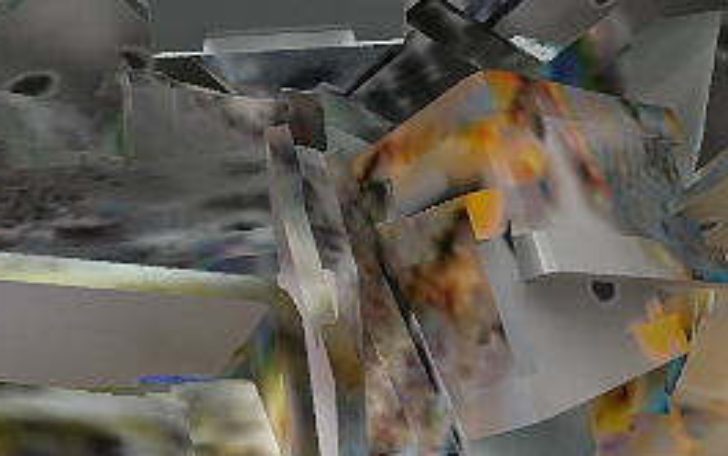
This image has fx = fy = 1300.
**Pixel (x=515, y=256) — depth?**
4.7 inches

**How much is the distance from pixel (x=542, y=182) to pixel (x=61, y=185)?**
1.8 inches

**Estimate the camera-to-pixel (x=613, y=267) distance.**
4.9 inches

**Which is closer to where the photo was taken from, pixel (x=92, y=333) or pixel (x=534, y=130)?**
pixel (x=92, y=333)

